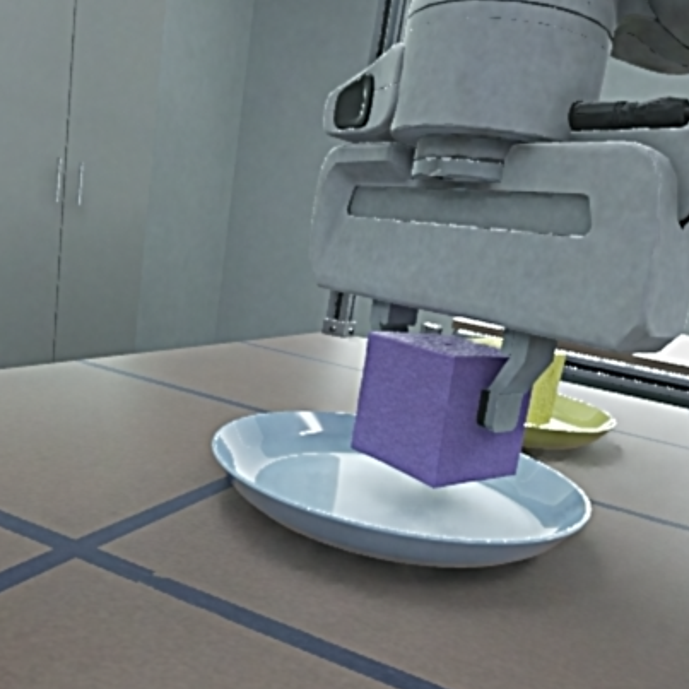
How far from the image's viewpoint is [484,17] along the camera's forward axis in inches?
11.02

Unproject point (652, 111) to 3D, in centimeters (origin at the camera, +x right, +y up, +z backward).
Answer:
(11.0, 8.2, -26.1)

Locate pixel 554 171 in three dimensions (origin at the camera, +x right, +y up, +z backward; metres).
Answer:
(0.081, 0.065, -0.277)

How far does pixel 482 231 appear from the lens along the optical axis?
0.994ft

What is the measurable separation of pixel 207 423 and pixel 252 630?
0.234 meters

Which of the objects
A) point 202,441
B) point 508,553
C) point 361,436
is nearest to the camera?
point 508,553

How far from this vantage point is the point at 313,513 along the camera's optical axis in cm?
26.1

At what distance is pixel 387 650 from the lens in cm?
21.6

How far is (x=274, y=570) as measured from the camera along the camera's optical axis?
0.258 m

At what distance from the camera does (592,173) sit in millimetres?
264

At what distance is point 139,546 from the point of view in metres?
0.260

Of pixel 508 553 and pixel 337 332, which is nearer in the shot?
pixel 508 553

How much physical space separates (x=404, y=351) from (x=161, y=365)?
32.3cm

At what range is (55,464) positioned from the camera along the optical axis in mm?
329

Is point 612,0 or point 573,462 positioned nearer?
point 612,0

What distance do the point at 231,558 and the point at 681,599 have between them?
19.1 centimetres

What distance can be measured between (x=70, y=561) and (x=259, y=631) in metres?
0.075
